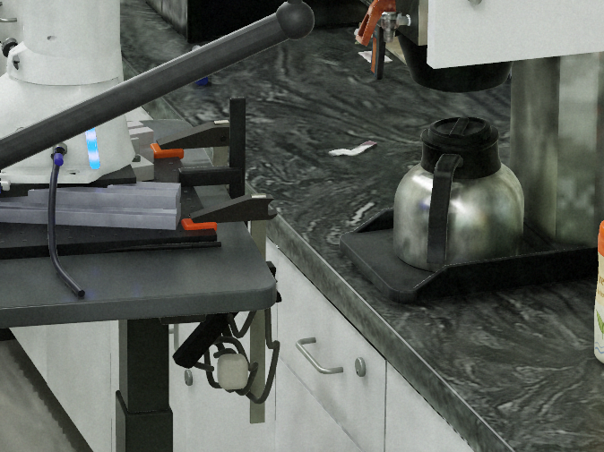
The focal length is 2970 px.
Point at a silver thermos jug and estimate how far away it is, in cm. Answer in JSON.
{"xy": [464, 197], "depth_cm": 371.4}
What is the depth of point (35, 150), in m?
2.815
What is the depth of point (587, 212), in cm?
375.3
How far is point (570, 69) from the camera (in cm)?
369.6
